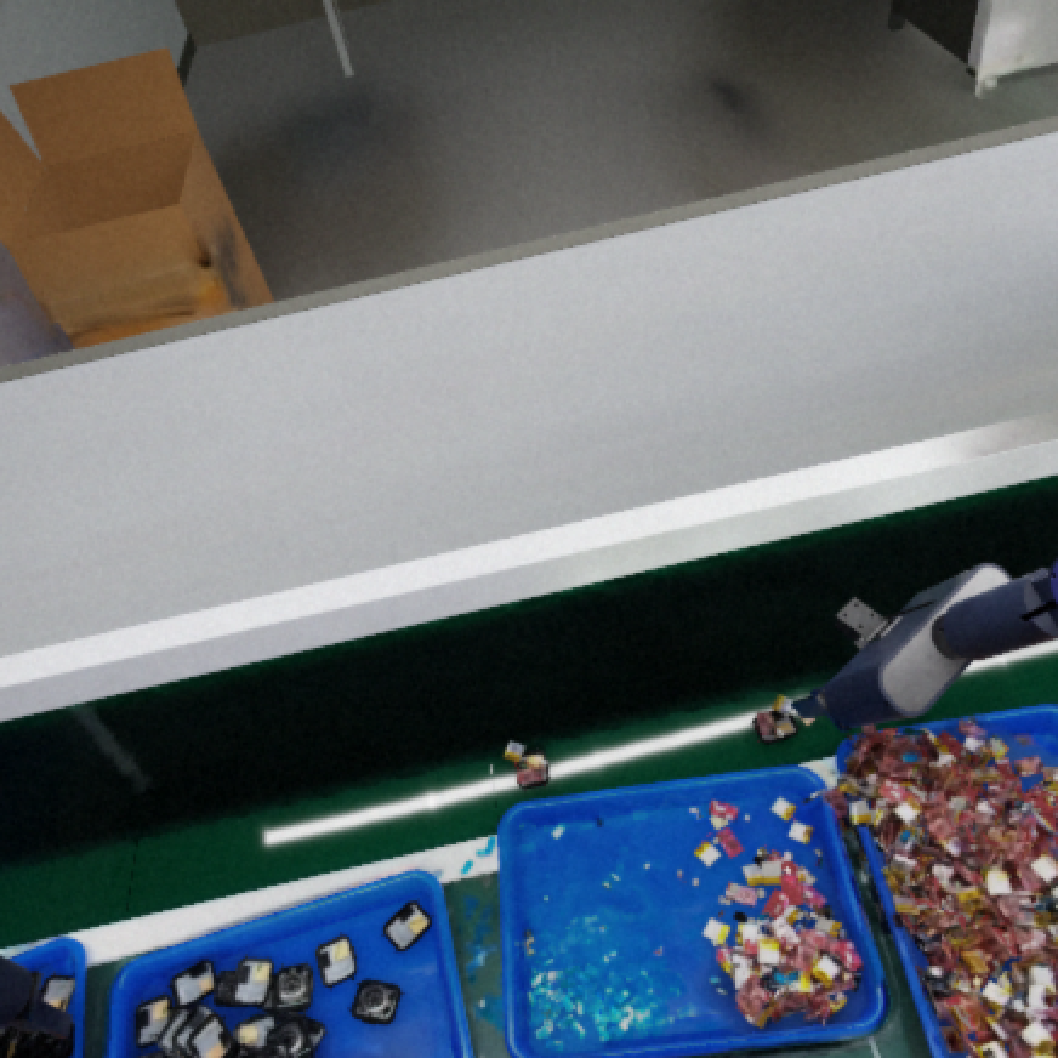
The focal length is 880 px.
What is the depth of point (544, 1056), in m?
0.778
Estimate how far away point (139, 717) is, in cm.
111.2
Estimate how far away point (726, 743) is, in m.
0.960
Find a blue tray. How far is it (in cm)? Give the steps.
Position in the image: (573, 852)
Edges: (500, 939), (861, 897)
Apparent span = sqrt((861 - 500)^2 + (939 - 897)^2) = 363 px
Real span: about 33.6 cm
Depth = focal length * real span / apparent span = 880 * 33.6 / 363 = 81.5 cm
